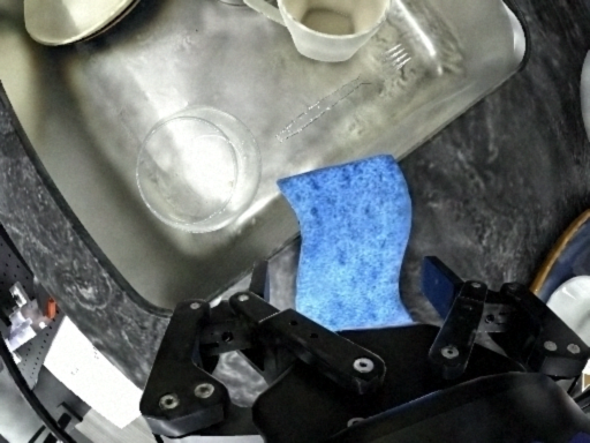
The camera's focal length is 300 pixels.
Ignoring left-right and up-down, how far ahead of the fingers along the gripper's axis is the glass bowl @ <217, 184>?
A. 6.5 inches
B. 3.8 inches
A.
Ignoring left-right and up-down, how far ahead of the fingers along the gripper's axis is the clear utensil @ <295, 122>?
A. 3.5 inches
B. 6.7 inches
B.
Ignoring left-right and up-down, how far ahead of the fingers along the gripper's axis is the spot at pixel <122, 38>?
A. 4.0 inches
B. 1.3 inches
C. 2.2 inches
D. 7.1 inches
D.
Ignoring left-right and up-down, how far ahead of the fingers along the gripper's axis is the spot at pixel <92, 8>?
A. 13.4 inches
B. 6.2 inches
B.
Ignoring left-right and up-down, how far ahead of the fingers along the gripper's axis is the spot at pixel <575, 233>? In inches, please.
0.6 inches.
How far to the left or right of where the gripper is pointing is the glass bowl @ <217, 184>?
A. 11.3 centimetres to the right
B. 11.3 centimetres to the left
B.
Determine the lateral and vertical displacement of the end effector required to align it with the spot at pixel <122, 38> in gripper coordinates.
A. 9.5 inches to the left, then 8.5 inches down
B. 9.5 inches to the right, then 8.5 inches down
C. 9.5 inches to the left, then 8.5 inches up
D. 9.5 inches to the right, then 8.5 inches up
C.
